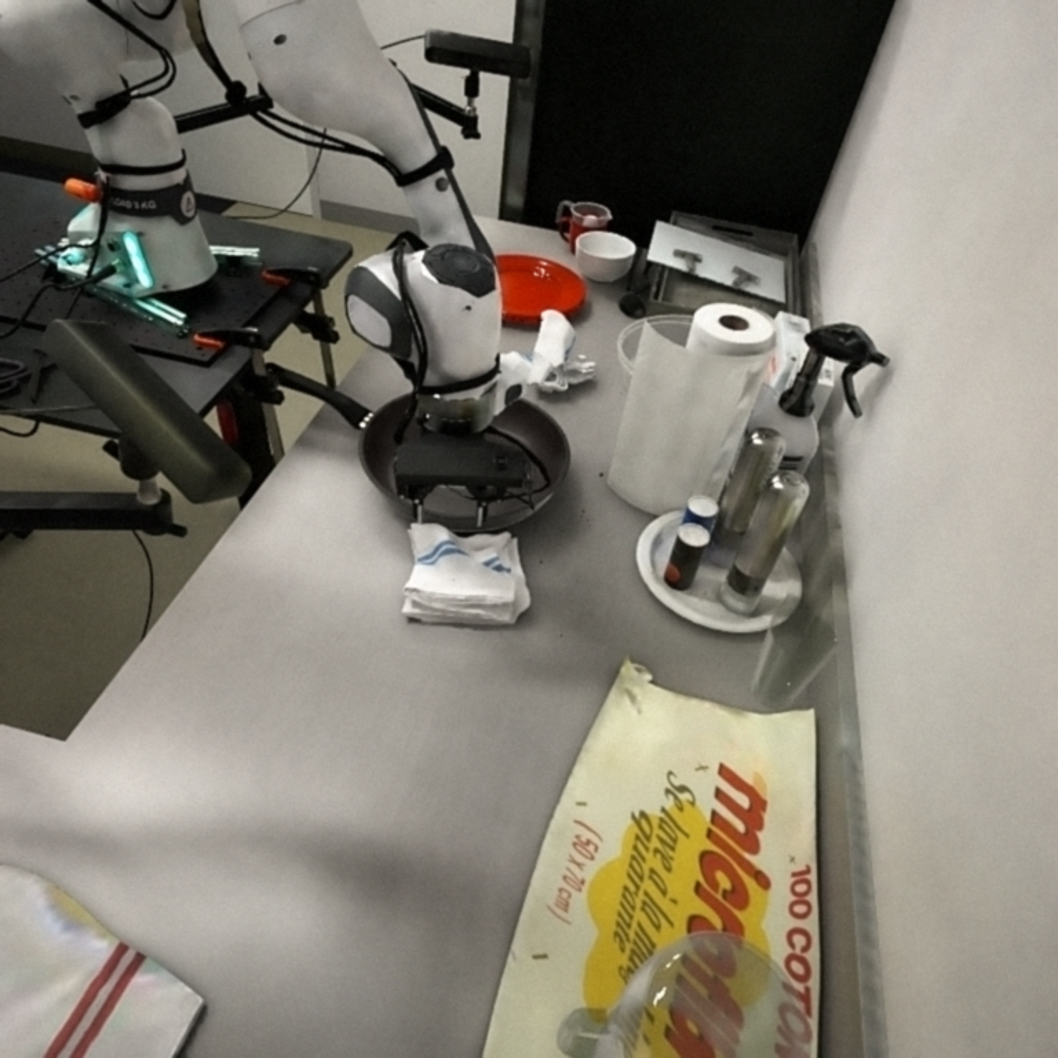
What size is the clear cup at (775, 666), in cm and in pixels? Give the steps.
Actual span: about 12.5 cm
Edge pixels: (752, 693), (820, 617)
Span in pixels = sqrt((820 - 752)^2 + (693 - 617)^2) = 102 px
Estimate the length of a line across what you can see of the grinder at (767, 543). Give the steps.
Actual span: about 4.9 cm
Edge pixels: (744, 533), (781, 550)
Span in pixels = sqrt((781 - 744)^2 + (550 - 533)^2) = 41 px
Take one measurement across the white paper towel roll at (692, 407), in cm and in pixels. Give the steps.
Actual span: about 16.7 cm
Edge pixels: (628, 390), (746, 422)
Span in pixels = sqrt((746 - 628)^2 + (422 - 390)^2) = 122 px
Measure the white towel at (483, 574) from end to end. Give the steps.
Actual span: about 14.5 cm
Edge pixels: (413, 572), (524, 576)
Span in pixels = sqrt((524 - 413)^2 + (576 - 572)^2) = 111 px
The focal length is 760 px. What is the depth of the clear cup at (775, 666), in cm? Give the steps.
Distance from the camera = focal length * actual span / span in pixels = 760 * 12.5 / 102 = 93.1 cm
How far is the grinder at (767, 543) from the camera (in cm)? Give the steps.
Distance from the camera = focal length * actual span / span in pixels = 760 * 4.9 / 41 = 90.8 cm
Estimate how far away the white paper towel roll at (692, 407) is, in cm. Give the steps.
Distance from the camera = focal length * actual span / span in pixels = 760 * 16.7 / 122 = 104.0 cm
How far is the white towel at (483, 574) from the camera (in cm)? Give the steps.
Distance from the camera = focal length * actual span / span in pixels = 760 * 14.5 / 111 = 99.3 cm
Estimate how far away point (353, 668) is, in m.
0.902
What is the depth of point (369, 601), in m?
0.977
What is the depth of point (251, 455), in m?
1.332
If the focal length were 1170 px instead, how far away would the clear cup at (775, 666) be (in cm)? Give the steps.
Distance from the camera = focal length * actual span / span in pixels = 1170 * 12.5 / 102 = 143.4 cm
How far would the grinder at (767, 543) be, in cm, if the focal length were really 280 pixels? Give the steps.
Distance from the camera = focal length * actual span / span in pixels = 280 * 4.9 / 41 = 33.5 cm
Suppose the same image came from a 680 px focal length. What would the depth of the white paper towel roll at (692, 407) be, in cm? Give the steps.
Distance from the camera = focal length * actual span / span in pixels = 680 * 16.7 / 122 = 93.1 cm
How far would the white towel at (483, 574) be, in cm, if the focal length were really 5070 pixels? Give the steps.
Distance from the camera = focal length * actual span / span in pixels = 5070 * 14.5 / 111 = 662.3 cm
